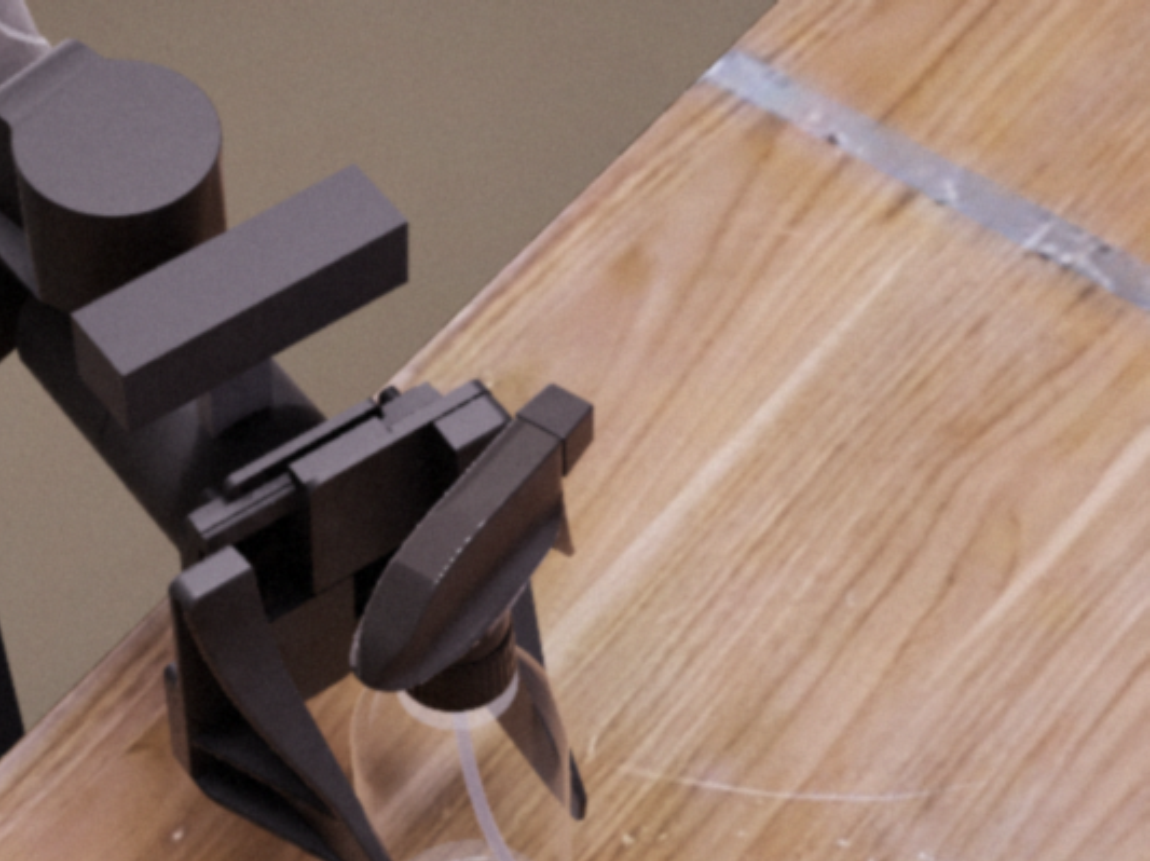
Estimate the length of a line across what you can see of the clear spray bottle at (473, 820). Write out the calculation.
True size ≈ 5.5 cm
Edges: (373, 830), (569, 811)
Size in the image = √((569 − 373)² + (830 − 811)²) = 197 px
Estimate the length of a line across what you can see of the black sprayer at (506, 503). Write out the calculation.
True size ≈ 9.0 cm
Edges: (412, 698), (562, 388)
Size in the image = √((562 − 412)² + (698 − 388)²) = 344 px
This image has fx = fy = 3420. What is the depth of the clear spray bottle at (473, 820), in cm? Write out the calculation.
Distance = focal length × true size / size in the image = 3420 × 5.5 / 197 = 95.5 cm
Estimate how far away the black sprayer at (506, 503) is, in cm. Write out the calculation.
Distance = focal length × true size / size in the image = 3420 × 9.0 / 344 = 89.5 cm
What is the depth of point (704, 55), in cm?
246.2
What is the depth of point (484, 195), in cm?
238.9
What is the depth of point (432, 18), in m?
2.50
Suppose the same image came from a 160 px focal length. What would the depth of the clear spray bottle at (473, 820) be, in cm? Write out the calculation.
Distance = focal length × true size / size in the image = 160 × 5.5 / 197 = 4.5 cm
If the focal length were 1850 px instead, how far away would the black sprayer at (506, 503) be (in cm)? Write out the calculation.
Distance = focal length × true size / size in the image = 1850 × 9.0 / 344 = 48.4 cm
